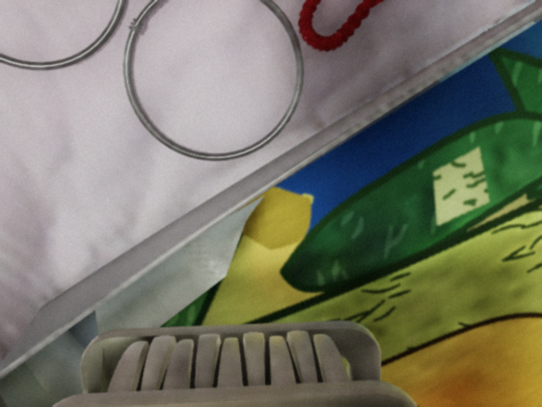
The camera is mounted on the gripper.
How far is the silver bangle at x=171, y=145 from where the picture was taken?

15 centimetres

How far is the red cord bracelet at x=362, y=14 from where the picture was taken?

14 centimetres

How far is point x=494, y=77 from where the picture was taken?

14 centimetres

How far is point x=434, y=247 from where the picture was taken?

16 centimetres

